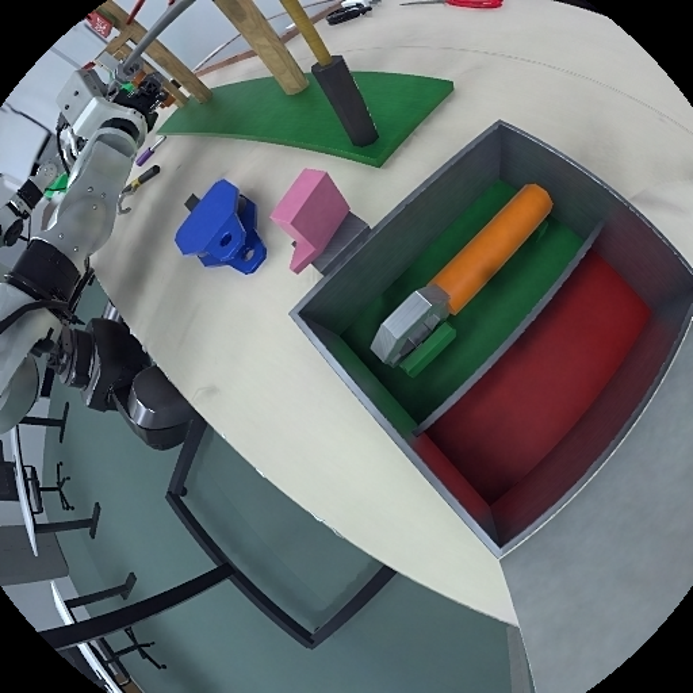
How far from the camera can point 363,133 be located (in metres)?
0.143

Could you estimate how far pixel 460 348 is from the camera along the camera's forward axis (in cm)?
11.7

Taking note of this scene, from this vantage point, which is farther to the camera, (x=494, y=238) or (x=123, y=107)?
(x=123, y=107)

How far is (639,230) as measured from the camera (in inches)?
2.52

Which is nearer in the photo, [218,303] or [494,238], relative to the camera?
[494,238]

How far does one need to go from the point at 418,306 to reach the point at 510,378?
0.175ft

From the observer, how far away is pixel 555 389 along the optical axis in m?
0.098

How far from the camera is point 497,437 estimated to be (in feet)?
0.341

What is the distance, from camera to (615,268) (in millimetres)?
91

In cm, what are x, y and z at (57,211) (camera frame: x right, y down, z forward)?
(-21.4, -10.0, 12.0)

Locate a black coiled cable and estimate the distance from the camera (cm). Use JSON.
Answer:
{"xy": [336, 19], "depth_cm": 24.0}

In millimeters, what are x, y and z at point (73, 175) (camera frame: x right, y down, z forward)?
(-221, -139, 129)

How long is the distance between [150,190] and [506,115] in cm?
41.8

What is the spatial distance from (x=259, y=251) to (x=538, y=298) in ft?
0.527

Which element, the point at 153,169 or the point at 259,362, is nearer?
the point at 259,362

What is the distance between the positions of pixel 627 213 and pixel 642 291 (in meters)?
0.042

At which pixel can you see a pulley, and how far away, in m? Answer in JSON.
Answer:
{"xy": [226, 209], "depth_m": 0.165}

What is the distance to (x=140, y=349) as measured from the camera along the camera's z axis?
375mm

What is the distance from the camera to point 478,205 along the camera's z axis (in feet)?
0.407
